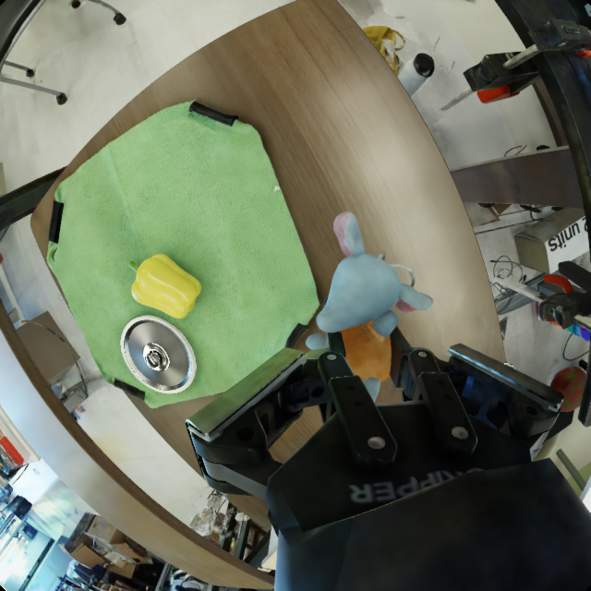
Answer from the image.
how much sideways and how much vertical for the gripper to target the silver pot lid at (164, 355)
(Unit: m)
Left by 0.184 m, down by 0.070 m
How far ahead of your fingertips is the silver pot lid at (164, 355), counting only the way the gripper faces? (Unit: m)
0.089 m
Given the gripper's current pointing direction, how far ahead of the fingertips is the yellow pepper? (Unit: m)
0.050 m
